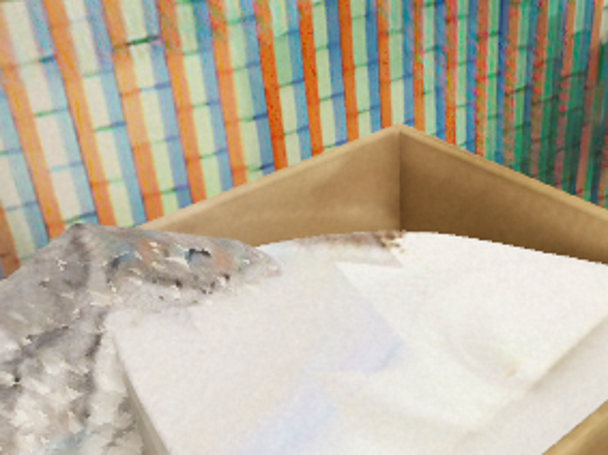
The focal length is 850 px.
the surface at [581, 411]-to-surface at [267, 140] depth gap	0.42 m.
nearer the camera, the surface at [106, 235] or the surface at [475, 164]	The surface at [106, 235].
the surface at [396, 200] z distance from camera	0.57 m.
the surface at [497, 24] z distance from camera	0.85 m.
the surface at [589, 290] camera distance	0.41 m.
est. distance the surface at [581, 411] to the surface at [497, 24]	0.59 m.
